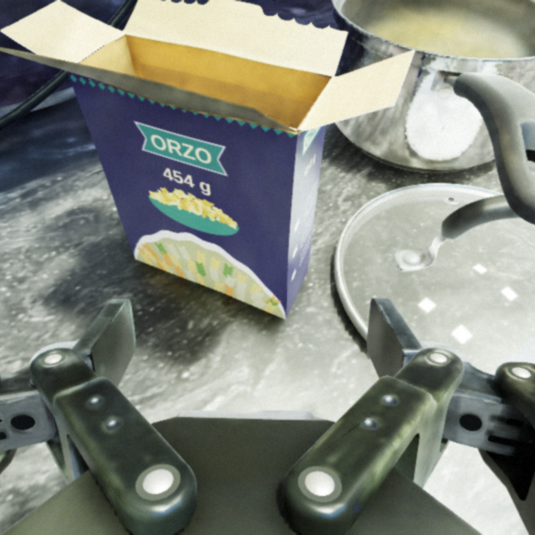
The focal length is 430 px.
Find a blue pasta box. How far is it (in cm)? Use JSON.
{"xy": [175, 97], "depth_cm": 14.4}
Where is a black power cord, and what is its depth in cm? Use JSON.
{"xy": [27, 105], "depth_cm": 36.9}
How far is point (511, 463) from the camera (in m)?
0.11
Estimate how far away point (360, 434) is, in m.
0.08
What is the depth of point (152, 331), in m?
0.25
